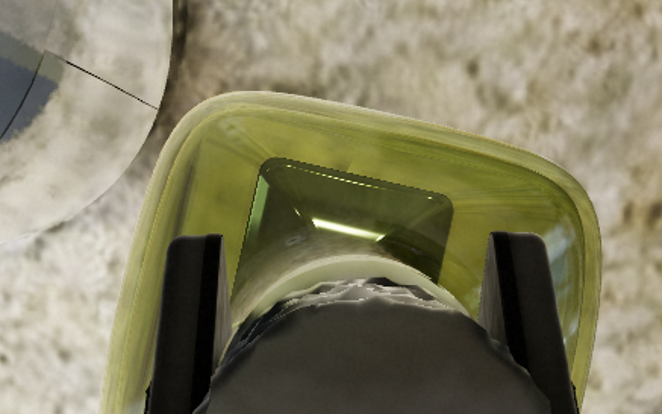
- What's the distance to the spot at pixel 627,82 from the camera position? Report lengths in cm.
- Roughly 39.0 cm from the viewpoint.
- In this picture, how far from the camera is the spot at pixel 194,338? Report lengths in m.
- Estimated at 0.114 m.
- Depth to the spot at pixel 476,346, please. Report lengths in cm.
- Estimated at 8.4 cm.
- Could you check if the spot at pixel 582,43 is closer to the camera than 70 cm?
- yep
